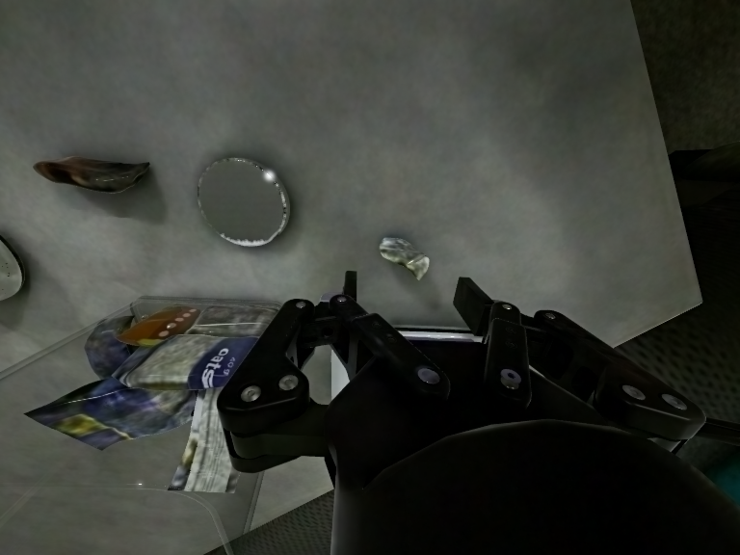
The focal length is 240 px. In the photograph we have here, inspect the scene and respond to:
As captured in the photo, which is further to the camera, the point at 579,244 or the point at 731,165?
the point at 731,165

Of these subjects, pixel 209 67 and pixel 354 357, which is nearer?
pixel 354 357

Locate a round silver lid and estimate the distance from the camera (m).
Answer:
[233, 211], 0.183 m

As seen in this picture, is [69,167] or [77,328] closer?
[69,167]

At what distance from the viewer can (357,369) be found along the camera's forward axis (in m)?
0.101

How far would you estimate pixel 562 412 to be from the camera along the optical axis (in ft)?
0.232

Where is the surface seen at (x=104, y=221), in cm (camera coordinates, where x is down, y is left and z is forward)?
(-4.5, 21.2, 19.5)

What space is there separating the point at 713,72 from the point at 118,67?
1037 mm

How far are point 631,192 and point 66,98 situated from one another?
41.8 cm

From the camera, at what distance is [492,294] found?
0.237 meters

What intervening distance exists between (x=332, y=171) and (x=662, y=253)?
1.000 feet

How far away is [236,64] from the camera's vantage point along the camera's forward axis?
6.18 inches

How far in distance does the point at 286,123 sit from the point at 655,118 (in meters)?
0.267

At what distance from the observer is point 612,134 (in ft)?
0.596

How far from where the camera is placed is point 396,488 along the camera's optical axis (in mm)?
39

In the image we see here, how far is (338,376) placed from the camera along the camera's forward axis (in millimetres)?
232

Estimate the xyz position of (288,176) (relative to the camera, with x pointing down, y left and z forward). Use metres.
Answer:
(-0.077, 0.062, 0.186)

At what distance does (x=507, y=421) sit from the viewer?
2.61 inches

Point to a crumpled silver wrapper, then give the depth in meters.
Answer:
[415, 261], 0.175 meters
